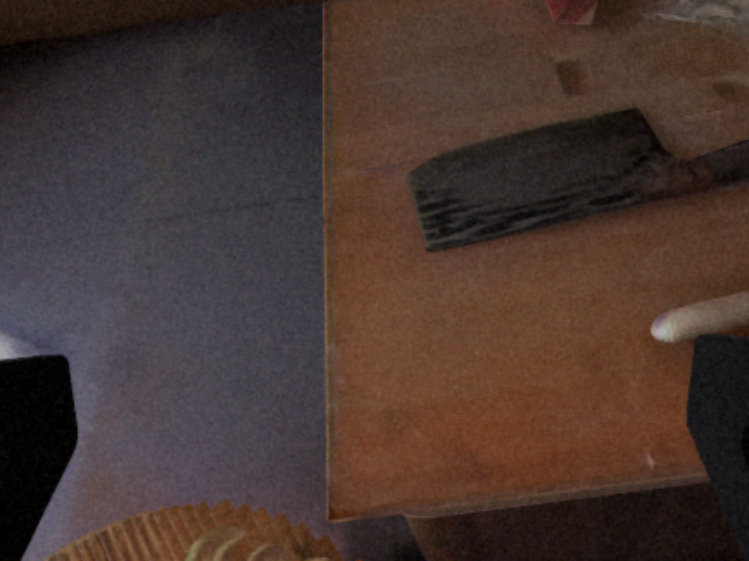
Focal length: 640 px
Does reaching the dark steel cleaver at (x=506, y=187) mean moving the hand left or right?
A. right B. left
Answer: A
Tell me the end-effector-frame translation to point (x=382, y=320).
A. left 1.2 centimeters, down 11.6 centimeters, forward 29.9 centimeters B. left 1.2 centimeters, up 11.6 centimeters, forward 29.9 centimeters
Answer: A
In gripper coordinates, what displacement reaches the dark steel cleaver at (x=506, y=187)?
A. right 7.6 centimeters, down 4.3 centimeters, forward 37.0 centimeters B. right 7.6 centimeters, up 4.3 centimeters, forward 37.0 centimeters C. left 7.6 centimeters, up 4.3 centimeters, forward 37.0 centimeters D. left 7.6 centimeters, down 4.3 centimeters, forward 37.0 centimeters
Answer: A
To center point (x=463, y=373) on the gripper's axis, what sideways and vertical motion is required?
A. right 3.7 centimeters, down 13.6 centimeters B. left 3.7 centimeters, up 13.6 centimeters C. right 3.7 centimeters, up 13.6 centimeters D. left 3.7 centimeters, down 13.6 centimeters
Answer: A
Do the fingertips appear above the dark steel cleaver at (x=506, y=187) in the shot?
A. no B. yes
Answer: A
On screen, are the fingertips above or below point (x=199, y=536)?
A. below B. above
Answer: B
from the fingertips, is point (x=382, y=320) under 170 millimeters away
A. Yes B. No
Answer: B
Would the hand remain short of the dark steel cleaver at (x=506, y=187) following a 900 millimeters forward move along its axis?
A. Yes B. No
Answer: B
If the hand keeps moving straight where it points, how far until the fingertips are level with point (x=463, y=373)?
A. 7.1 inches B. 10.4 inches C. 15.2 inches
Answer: B
